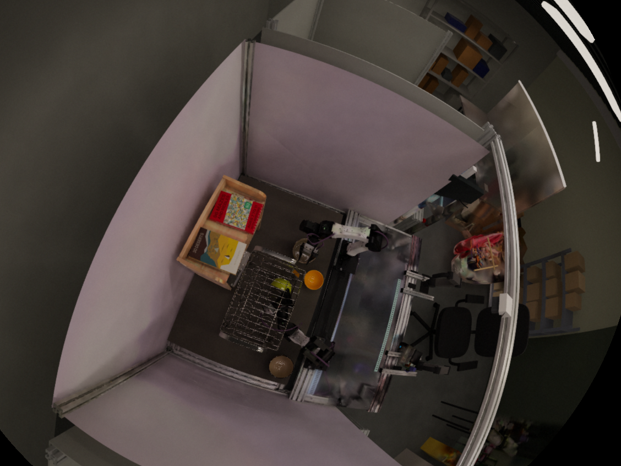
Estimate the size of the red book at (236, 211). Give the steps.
True span ≈ 18.8 cm
Edge pixels: (215, 204), (258, 219)
Span in the image = √((258 - 215)² + (219 - 204)²) = 46 px
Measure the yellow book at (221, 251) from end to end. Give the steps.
True span ≈ 20.0 cm
Edge pixels: (193, 242), (241, 259)
Span in the image = √((241 - 193)² + (259 - 242)²) = 51 px
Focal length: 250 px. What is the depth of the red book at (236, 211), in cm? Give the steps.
Depth = focal length · true span / span in the image = 250 · 18.8 / 46 = 102.2 cm
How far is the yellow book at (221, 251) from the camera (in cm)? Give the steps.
Depth = focal length · true span / span in the image = 250 · 20.0 / 51 = 98.0 cm
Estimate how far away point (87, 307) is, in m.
0.411
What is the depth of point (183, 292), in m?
1.212
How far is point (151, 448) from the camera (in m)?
0.328
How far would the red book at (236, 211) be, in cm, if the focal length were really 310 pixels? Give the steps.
Depth = focal length · true span / span in the image = 310 · 18.8 / 46 = 126.7 cm
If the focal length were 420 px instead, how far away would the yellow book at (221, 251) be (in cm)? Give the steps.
Depth = focal length · true span / span in the image = 420 · 20.0 / 51 = 164.7 cm
